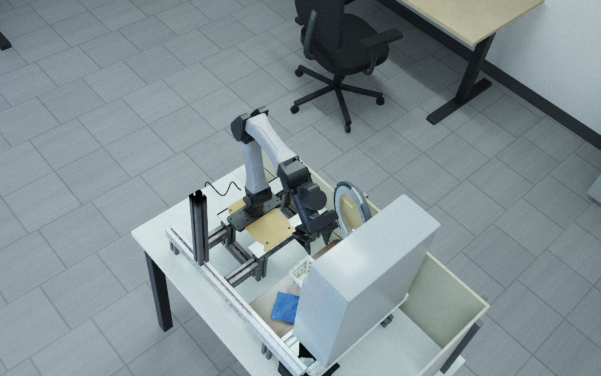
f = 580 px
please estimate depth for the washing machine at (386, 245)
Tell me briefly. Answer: Maybe 1.57 m.
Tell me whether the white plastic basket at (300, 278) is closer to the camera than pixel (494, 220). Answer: Yes.
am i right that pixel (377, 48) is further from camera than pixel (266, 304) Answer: Yes.
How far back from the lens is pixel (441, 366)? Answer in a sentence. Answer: I'd say 1.91 m.
